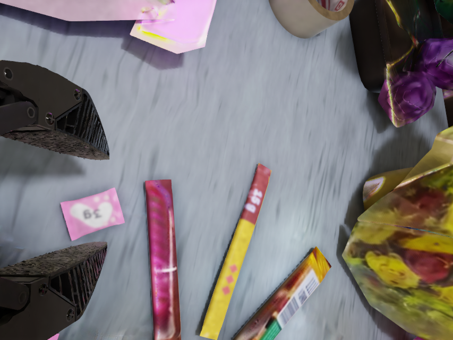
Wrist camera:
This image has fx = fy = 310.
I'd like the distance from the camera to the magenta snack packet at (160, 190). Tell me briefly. It's 10.4 inches away.
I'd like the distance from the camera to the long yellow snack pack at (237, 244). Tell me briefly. It's 11.6 inches away.
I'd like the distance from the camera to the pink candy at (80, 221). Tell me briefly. It's 9.0 inches away.
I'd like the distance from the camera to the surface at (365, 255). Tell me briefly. It's 13.6 inches away.
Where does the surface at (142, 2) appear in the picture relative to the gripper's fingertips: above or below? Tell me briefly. The surface at (142, 2) appears above the gripper's fingertips in the picture.
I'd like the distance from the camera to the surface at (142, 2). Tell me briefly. It's 9.4 inches away.
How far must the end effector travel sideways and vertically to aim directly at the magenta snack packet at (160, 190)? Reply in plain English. 0.6 inches to the right and 0.3 inches up to line up with the magenta snack packet at (160, 190).
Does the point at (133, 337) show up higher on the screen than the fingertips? No.
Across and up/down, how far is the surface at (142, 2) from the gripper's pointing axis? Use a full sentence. It's 0.4 inches to the right and 5.9 inches up in the gripper's frame.
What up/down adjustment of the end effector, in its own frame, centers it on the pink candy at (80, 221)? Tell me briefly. Move 0.6 inches down.
